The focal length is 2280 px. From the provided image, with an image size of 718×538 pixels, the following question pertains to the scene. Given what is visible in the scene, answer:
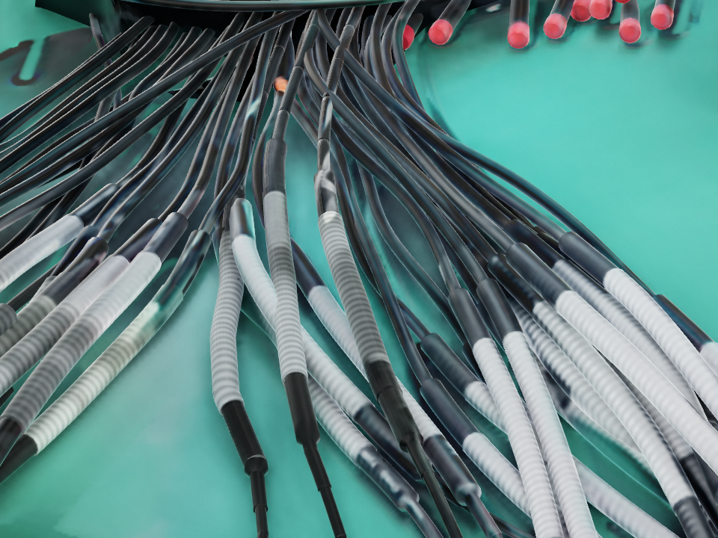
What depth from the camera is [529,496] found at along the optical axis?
648mm

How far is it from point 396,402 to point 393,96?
0.601ft

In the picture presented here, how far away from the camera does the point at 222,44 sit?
850 mm

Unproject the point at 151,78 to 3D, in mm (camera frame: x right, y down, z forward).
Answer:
(-78, -72, 862)

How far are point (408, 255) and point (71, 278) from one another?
0.367ft

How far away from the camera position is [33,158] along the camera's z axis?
829 mm

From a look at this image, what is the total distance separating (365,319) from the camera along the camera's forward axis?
2.307 feet

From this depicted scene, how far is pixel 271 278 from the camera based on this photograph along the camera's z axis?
2.425 ft

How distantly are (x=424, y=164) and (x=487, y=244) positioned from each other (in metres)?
0.059

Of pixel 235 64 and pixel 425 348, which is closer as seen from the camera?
pixel 425 348

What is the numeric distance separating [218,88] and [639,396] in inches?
9.48

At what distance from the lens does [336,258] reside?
72.7 centimetres

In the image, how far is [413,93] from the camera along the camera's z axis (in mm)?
839

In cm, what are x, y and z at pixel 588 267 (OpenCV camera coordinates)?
(7.2, 0.0, 71.3)

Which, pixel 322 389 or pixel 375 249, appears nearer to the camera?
pixel 322 389

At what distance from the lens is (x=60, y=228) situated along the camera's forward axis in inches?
30.05

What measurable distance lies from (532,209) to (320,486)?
0.141 meters

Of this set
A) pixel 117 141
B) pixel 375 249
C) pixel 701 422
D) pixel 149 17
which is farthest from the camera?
pixel 149 17

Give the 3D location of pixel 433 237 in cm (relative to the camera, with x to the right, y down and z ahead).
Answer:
(2.5, -1.1, 75.6)

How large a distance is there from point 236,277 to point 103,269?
0.045 metres

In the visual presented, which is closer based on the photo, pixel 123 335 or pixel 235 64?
pixel 123 335

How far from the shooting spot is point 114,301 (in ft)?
2.352

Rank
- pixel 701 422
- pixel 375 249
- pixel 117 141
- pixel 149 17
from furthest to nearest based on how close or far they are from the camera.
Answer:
pixel 149 17
pixel 117 141
pixel 375 249
pixel 701 422
